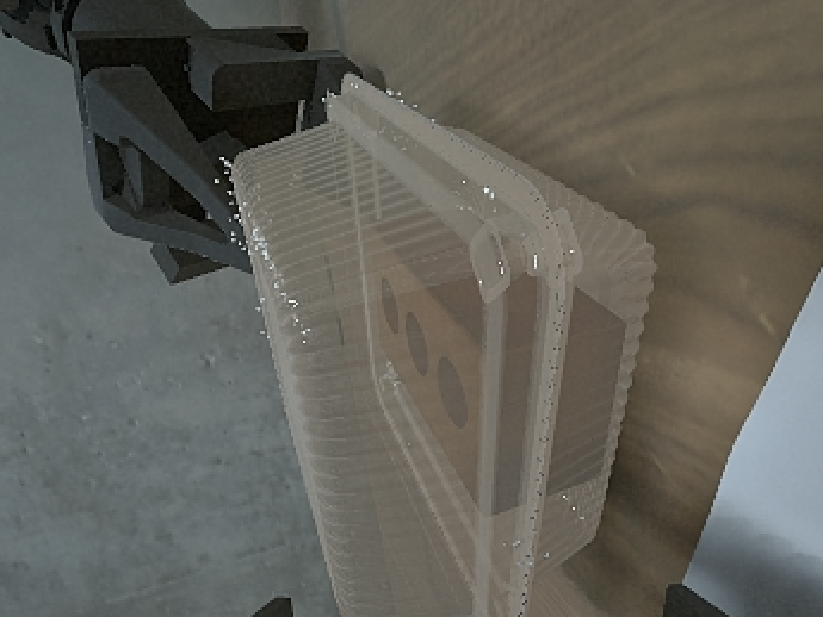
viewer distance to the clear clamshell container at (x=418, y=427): 11.3 centimeters
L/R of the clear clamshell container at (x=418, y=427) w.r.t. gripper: left
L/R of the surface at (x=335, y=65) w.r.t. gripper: left
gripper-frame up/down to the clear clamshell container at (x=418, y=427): 3.4 centimeters up
